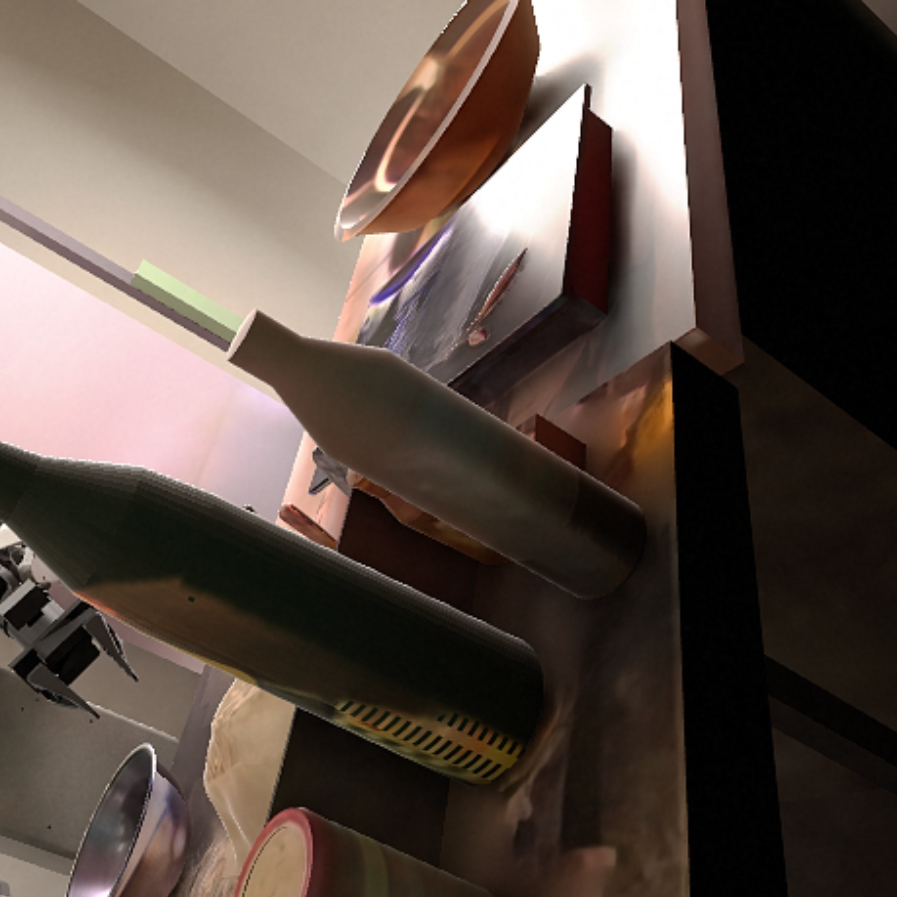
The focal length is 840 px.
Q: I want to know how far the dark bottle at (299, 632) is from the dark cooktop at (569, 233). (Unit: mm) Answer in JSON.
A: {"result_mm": 410}
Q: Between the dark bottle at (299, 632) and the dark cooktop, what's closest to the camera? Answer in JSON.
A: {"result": "dark bottle"}
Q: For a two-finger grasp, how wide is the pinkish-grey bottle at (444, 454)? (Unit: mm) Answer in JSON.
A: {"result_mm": 59}
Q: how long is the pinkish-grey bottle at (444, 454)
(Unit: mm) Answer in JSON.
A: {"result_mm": 236}
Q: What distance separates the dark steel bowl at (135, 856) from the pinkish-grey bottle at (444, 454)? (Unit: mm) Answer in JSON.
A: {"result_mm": 557}
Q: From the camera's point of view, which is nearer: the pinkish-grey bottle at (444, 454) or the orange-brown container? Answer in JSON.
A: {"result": "pinkish-grey bottle"}
